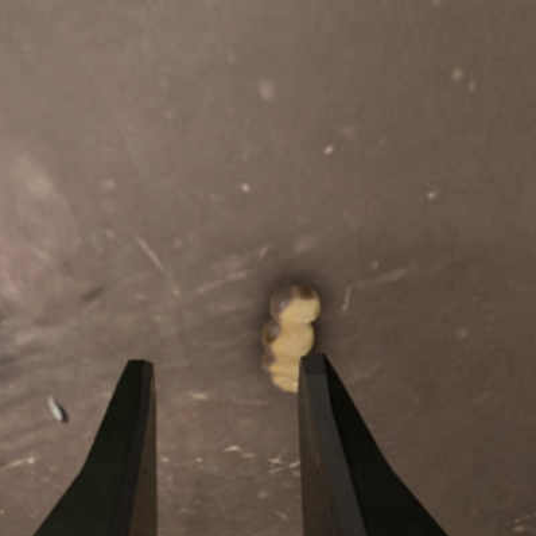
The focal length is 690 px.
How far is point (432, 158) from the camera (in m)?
0.17
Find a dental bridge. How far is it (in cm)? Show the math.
Location: (280, 354)
Endpoints: (262, 332), (313, 342)
Size in pixels = sqrt((313 - 262)^2 + (342 - 332)^2) = 52 px
Actual size ≈ 1.4 cm
Depth = focal length * actual size / size in pixels = 690 * 1.4 / 52 = 18.6 cm
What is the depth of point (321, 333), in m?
0.20
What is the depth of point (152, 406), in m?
0.12
